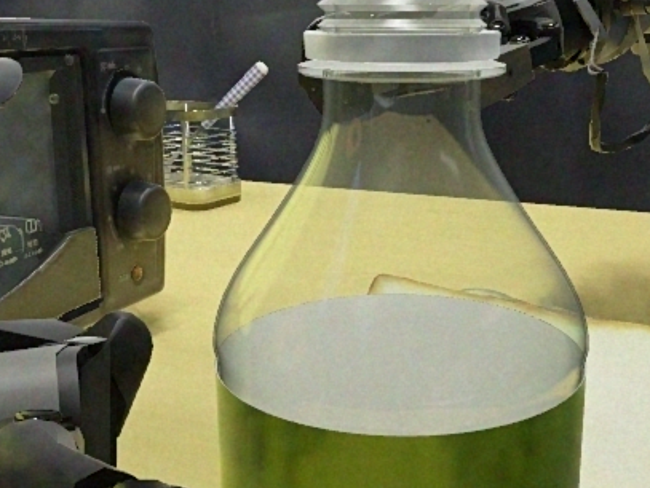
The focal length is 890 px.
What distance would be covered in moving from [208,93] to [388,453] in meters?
1.456

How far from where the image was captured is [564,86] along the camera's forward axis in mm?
1306

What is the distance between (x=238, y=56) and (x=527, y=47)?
3.777 feet

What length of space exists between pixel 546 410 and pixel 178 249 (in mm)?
672

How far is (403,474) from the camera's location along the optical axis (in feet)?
0.415

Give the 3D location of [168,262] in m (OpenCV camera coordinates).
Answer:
(-0.129, 0.015, 0.746)

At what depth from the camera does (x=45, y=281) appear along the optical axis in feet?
1.645

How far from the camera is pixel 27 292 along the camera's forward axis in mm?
490

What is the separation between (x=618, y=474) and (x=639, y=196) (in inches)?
45.77

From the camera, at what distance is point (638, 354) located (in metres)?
0.284

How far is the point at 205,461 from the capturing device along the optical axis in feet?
1.376

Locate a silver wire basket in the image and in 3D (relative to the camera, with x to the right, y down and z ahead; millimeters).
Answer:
(202, 198), at (-125, -47, 919)

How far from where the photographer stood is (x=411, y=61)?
0.128 meters

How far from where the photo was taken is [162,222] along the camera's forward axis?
0.565 m

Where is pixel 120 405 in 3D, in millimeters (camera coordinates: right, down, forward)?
(-30, 24, 134)

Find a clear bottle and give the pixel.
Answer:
(356, 375)
